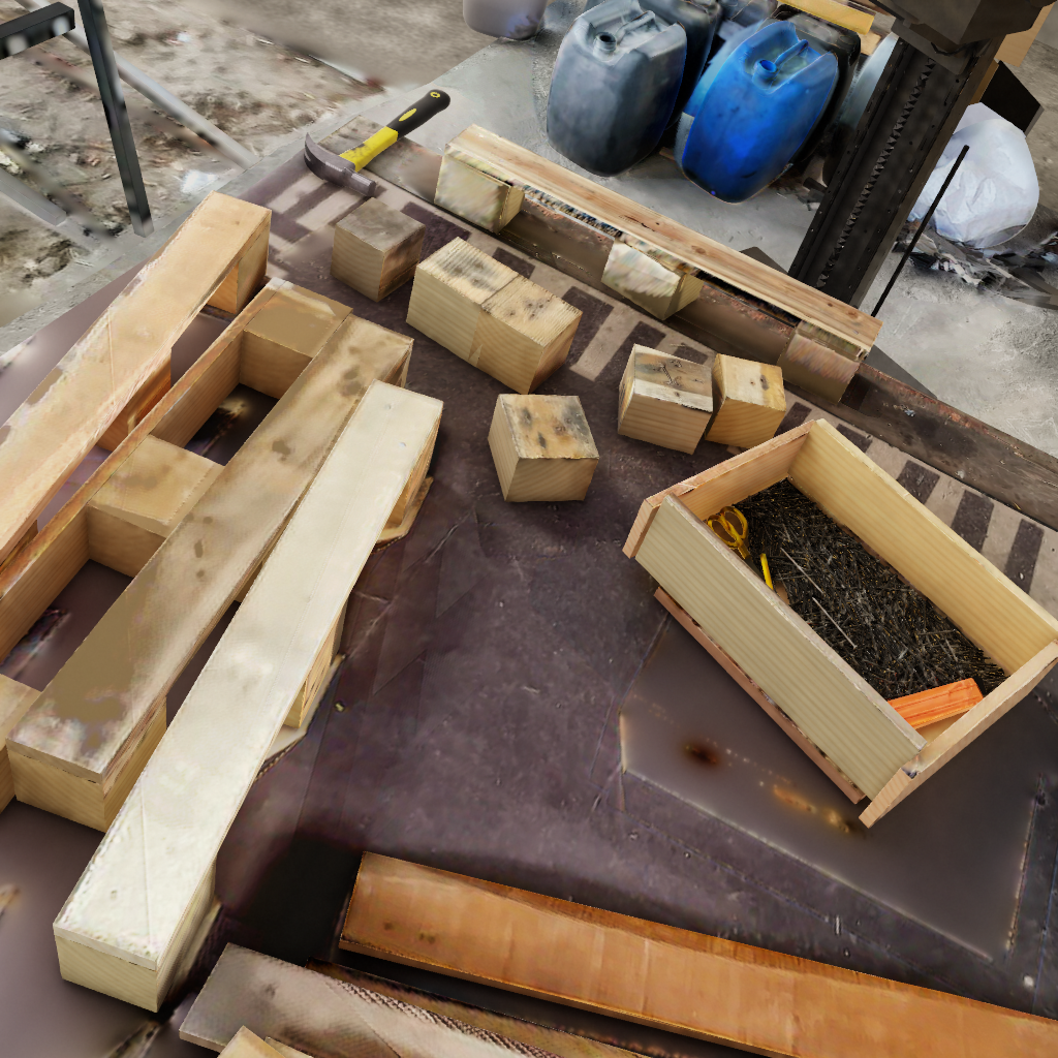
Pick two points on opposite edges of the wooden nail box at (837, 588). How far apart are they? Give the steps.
True span ≈ 35.7 cm
Edges: (721, 462), (975, 738)
Span in the image = √((975 - 721)² + (738 - 462)²) = 375 px
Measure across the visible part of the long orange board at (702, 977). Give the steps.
True span ≈ 8.3 cm
Edges: (689, 1036), (713, 936)
Span in the image = √((713 - 689)² + (1036 - 936)²) = 103 px
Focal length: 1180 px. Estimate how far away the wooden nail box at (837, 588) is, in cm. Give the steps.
Depth = focal length × true span / span in the image = 1180 × 35.7 / 375 = 112.3 cm
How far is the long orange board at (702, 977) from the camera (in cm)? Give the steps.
Depth = focal length × true span / span in the image = 1180 × 8.3 / 103 = 95.1 cm
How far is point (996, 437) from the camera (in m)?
1.52
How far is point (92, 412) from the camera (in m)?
1.07
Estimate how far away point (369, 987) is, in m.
0.86
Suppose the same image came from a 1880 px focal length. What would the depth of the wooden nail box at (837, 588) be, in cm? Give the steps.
Depth = focal length × true span / span in the image = 1880 × 35.7 / 375 = 179.0 cm
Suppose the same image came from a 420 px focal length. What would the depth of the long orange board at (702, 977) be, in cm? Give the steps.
Depth = focal length × true span / span in the image = 420 × 8.3 / 103 = 33.8 cm
